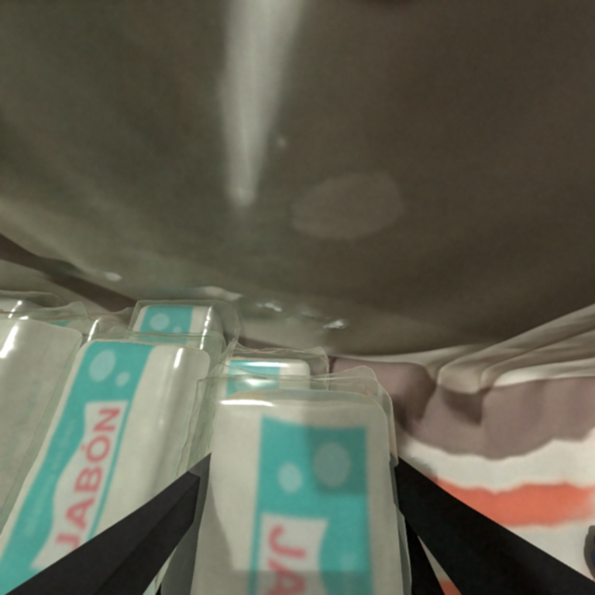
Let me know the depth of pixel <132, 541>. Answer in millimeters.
About 37 mm from the camera.
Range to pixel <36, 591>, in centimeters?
I'd estimate 2.9 cm.
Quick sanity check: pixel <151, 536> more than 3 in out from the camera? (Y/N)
N
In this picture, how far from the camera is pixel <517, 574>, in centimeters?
Somewhere near 2.9 cm.
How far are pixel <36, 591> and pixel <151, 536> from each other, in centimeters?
I'd say 1.4 cm.
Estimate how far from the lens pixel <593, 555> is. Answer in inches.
Roughly 5.2 in from the viewpoint.
